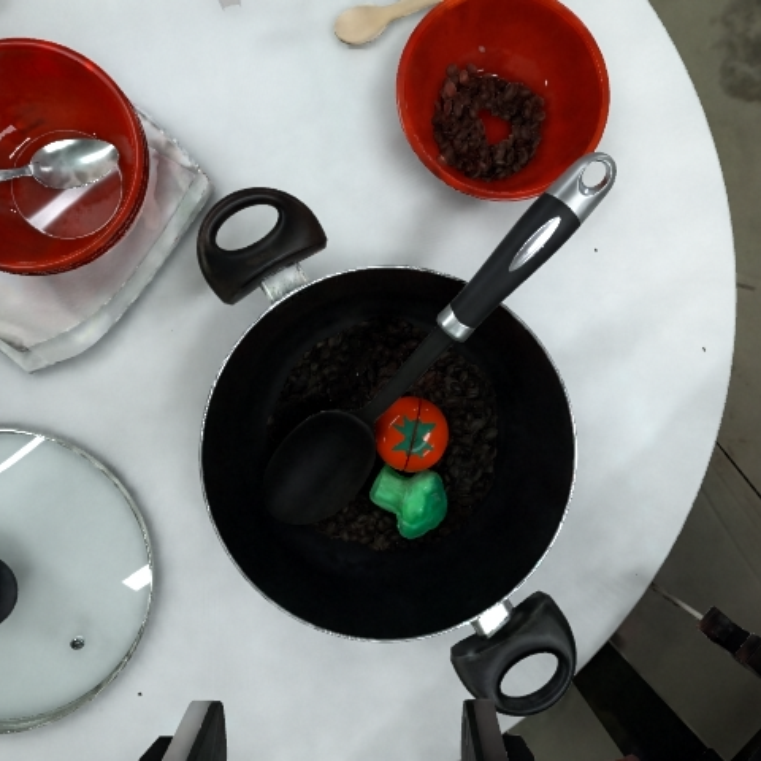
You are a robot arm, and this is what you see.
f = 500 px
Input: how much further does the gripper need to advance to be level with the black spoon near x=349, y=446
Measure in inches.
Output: around 11.1 inches
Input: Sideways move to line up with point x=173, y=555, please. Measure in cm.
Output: 16.6 centimeters to the left
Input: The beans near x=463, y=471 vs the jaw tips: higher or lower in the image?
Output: higher
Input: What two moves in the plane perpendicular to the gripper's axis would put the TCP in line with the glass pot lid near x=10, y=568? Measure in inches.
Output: 10.9 inches to the left, then 4.7 inches down
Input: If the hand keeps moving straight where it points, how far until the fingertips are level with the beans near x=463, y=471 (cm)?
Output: around 29.1 centimeters
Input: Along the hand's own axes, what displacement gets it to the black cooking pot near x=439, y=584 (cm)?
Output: 5.3 centimeters to the right, then 13.1 centimeters down, then 23.6 centimeters forward
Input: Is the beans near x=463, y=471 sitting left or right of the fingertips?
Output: right
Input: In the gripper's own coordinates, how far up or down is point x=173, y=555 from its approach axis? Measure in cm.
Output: 13.1 centimeters down
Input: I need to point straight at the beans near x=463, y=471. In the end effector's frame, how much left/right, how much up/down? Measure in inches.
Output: 3.1 inches to the right, then 2.5 inches down
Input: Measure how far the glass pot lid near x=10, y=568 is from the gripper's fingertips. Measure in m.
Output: around 0.385 meters
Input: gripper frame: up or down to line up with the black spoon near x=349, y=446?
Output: down
